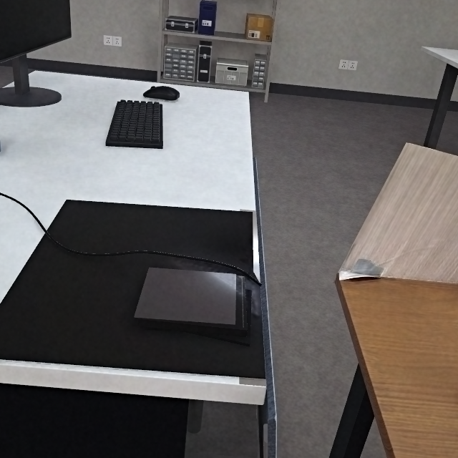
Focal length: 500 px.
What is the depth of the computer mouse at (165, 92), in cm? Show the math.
Physical span ~ 10.0 cm
Edges: (147, 90), (179, 95)
Span in the image = sqrt((179 - 147)**2 + (95 - 90)**2) = 32 px
Depth = focal length * physical span / span in the image = 500 * 10.0 / 32 = 156.2 cm
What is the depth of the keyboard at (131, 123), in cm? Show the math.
Physical span ~ 13.0 cm
Edges: (110, 122), (162, 125)
Span in the image = sqrt((162 - 110)**2 + (125 - 122)**2) = 52 px
Depth = focal length * physical span / span in the image = 500 * 13.0 / 52 = 125.0 cm
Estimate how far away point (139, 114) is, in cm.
132.6
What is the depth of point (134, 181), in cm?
98.9
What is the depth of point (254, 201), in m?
0.959
